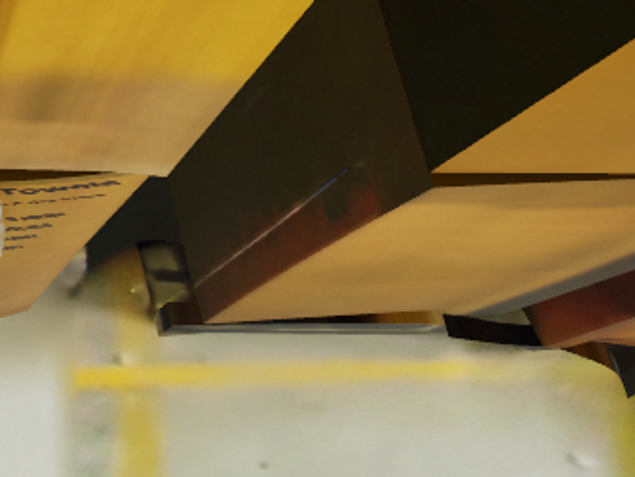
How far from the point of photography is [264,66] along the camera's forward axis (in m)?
2.350

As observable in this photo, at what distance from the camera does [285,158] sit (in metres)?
2.333

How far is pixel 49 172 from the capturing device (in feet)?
5.605

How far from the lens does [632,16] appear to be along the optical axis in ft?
4.487

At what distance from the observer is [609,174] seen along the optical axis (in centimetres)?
194.6

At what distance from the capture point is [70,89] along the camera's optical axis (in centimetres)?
139.0

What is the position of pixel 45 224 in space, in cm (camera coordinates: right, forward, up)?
(-46.4, 198.9, 2.3)

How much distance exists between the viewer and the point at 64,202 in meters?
1.868

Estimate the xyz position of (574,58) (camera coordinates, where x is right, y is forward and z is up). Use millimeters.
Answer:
(306, 1473, 218)

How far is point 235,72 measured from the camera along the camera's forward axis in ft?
4.571

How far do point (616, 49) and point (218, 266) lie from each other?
5.058 feet

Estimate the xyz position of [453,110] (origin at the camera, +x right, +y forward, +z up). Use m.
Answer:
(0.193, 1.741, 0.185)

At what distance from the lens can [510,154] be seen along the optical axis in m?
1.783
